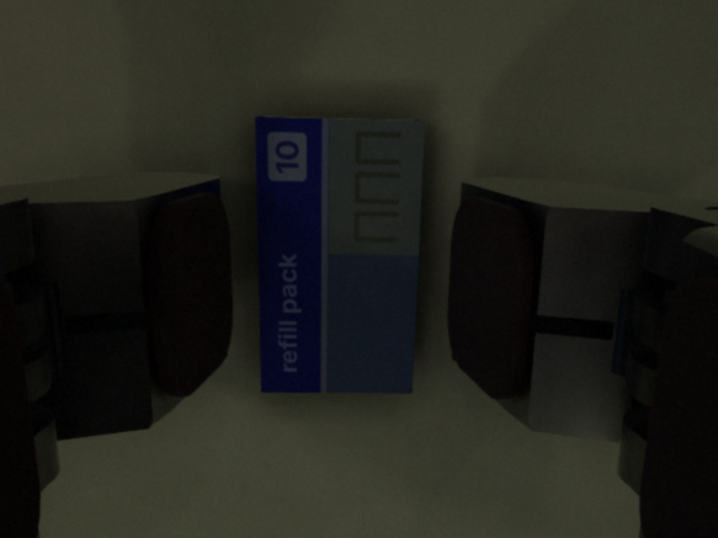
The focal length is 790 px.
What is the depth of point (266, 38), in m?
0.156
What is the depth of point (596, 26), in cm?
15.8
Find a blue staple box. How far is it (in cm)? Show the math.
Position in the image: (318, 286)
Edges: (337, 392), (339, 119)
Size in the image = sqrt((339 - 337)**2 + (392 - 119)**2) = 273 px
Actual size ~ 5.4 cm
Depth = focal length * actual size / size in the image = 790 * 5.4 / 273 = 15.6 cm
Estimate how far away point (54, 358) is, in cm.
10.7
